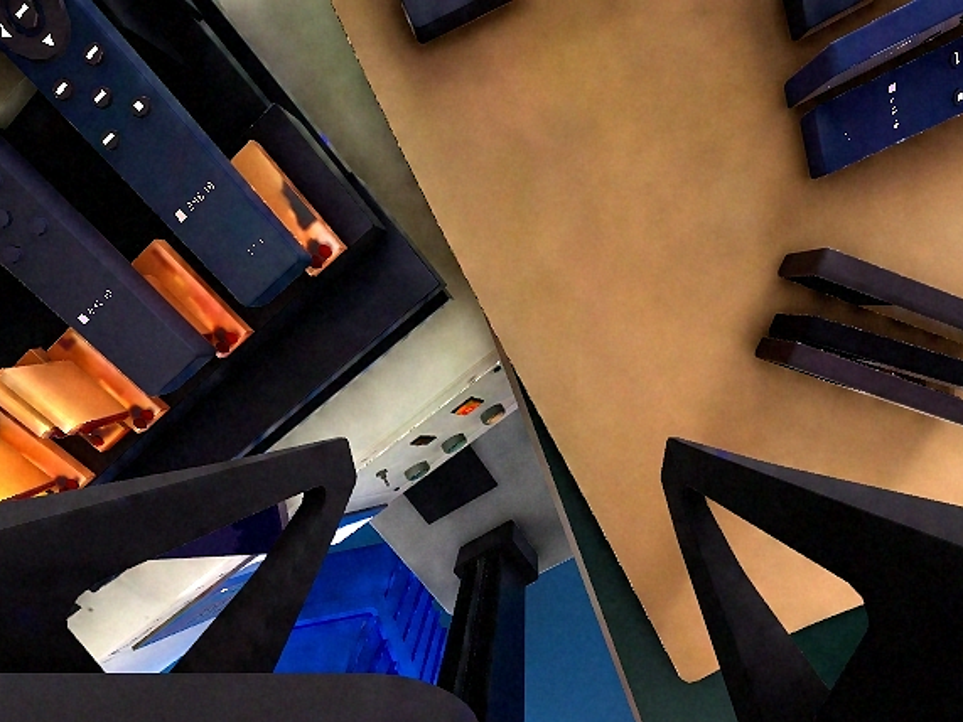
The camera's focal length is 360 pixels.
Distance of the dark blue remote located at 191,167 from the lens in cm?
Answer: around 14.1 cm
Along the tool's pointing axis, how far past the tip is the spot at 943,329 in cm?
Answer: around 13.3 cm
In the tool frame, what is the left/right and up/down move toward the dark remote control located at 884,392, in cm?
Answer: right: 21.5 cm, down: 2.7 cm
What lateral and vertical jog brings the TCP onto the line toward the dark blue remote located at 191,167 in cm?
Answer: left: 12.7 cm, up: 8.1 cm
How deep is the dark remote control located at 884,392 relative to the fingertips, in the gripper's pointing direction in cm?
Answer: around 11.1 cm
